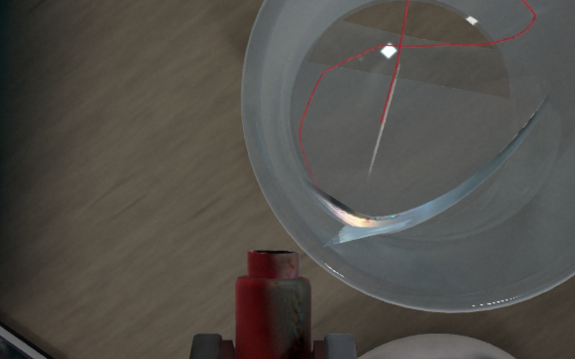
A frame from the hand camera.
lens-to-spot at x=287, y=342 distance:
0.141 meters.
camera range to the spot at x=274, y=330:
0.141 meters.
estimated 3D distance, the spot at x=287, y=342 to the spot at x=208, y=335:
0.015 meters.
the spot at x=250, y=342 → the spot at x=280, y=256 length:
0.017 meters.
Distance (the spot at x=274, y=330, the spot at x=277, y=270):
0.011 meters.
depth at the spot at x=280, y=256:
0.144 meters.
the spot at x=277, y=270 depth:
0.143 meters.
